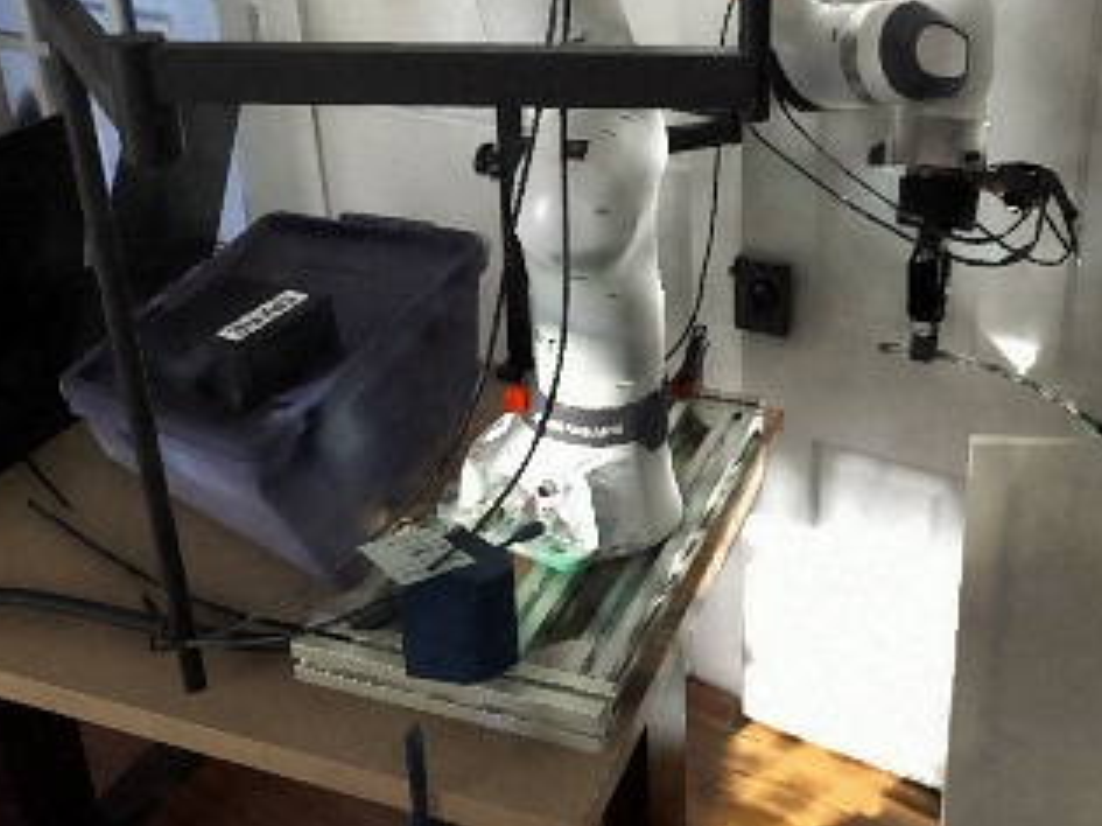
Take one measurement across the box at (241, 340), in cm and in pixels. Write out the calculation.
True span: about 16.3 cm
Edge pixels: (163, 384), (326, 294)
Apparent span = sqrt((326 - 163)^2 + (384 - 294)^2) = 186 px
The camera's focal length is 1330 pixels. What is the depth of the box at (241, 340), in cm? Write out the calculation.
Depth = focal length * true span / apparent span = 1330 * 16.3 / 186 = 116.6 cm
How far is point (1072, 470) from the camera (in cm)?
132.1
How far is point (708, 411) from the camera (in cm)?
138.9
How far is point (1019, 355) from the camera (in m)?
1.642
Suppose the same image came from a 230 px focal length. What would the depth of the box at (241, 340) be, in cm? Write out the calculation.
Depth = focal length * true span / apparent span = 230 * 16.3 / 186 = 20.2 cm
